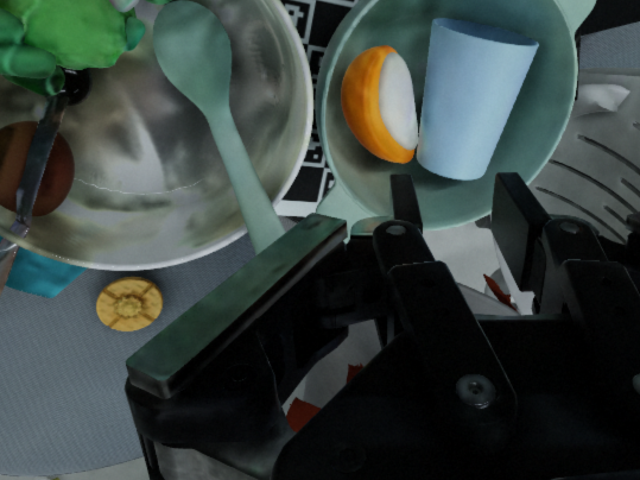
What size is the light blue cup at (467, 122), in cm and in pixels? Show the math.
Physical size ≈ 7.8 cm
Edges: (456, 179), (487, 25)
Apparent size = √((487 − 456)² + (179 − 25)²) = 157 px
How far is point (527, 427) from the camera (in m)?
0.08
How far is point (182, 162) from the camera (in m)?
0.24
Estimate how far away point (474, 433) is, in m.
0.07
